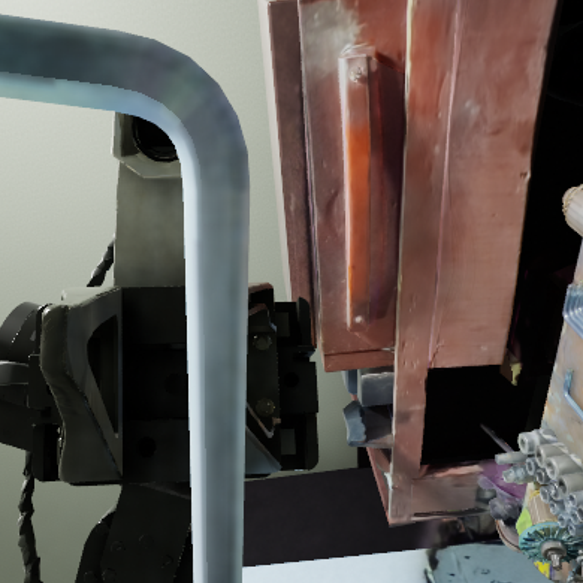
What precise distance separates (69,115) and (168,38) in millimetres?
272

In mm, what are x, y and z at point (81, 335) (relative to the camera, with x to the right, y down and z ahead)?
(-46, 10, 115)

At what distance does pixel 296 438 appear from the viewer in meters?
0.196

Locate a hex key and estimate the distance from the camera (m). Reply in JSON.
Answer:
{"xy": [217, 507], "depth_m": 0.064}

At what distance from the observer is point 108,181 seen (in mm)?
1292

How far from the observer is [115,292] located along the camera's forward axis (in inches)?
6.45

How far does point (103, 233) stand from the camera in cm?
135.0

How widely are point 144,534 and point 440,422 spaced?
165.6 centimetres

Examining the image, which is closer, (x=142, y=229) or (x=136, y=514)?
(x=142, y=229)

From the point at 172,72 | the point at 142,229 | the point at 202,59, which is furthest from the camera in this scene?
the point at 202,59

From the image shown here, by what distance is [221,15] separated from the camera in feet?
3.832

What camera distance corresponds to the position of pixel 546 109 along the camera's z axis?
110.1cm

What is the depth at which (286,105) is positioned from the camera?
0.704m

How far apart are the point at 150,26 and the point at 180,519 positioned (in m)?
1.148

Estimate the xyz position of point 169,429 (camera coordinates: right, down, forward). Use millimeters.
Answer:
(-40, 46, 171)

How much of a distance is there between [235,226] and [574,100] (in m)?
1.083

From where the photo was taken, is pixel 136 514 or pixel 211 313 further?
pixel 136 514

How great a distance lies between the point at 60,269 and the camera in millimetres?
1381
